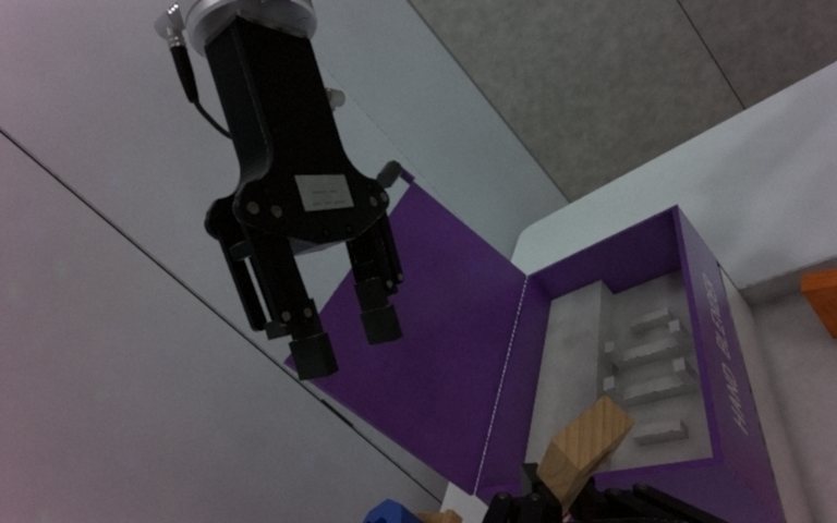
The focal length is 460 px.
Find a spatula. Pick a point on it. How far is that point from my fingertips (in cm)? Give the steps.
Where the fingertips would meet: at (547, 479), depth ~ 18.3 cm
Spatula: at (596, 429), depth ~ 13.3 cm
Forward = object depth - fingertip depth = 13.3 - 18.3 = -5.0 cm
Right of the fingertips ~ 0.0 cm
Down from the fingertips ~ -3.8 cm
Straight-line distance = sqrt(forward**2 + right**2 + down**2) = sqrt((-5.0)**2 + 0.0**2 + (-3.8)**2) = 6.3 cm
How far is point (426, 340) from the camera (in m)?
0.323
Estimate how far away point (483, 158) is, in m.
0.893
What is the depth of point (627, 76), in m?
0.973
